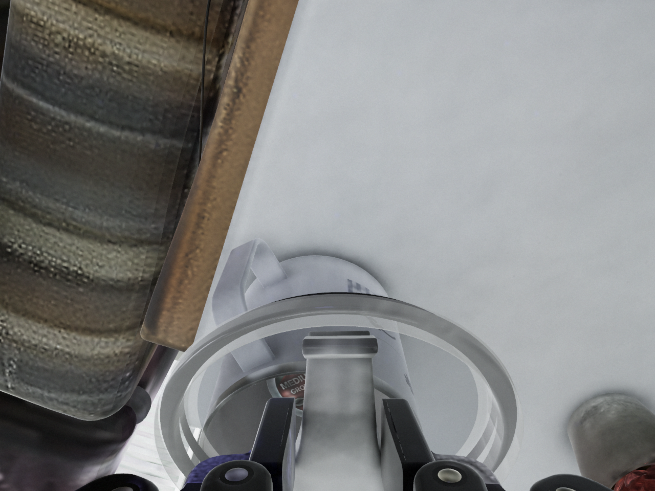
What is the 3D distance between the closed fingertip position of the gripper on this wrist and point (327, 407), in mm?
15

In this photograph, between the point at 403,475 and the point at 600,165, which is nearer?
the point at 403,475

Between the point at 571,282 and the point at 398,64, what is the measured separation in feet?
0.504

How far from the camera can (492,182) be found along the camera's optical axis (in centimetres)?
25.3

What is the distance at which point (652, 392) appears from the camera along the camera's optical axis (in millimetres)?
306

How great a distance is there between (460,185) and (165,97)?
176 millimetres

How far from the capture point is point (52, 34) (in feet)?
0.898

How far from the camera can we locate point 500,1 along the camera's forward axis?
0.220 metres

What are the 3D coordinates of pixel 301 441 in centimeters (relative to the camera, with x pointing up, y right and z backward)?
(-5.1, -0.7, -12.9)

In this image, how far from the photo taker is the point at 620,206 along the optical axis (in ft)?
0.847

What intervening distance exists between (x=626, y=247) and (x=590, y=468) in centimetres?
12.5

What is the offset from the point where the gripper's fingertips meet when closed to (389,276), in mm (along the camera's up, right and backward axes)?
(33, 31, -142)

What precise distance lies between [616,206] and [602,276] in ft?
0.135

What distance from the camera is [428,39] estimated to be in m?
0.226

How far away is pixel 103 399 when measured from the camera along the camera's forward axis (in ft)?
1.206

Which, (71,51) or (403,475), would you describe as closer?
(403,475)

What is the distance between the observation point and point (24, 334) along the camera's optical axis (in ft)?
1.129

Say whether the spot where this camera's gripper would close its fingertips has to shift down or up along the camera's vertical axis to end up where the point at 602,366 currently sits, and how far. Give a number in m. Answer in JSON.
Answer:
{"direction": "down", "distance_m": 0.023}

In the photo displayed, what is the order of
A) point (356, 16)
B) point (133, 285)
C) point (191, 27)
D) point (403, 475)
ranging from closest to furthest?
point (403, 475) < point (356, 16) < point (191, 27) < point (133, 285)

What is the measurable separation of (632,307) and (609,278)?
0.083 ft

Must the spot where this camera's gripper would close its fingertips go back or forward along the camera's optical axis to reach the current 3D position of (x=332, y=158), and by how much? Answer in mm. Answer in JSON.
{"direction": "forward", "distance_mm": 115}

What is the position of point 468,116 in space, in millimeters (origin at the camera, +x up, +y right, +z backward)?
(62, 68, -240)

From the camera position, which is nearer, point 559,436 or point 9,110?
point 9,110

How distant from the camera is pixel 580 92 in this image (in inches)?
9.26

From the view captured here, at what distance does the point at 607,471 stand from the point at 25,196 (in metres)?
0.374

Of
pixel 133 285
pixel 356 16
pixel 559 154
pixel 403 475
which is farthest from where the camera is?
pixel 133 285

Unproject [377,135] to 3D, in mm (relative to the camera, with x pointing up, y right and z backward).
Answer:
(54, 24, -243)
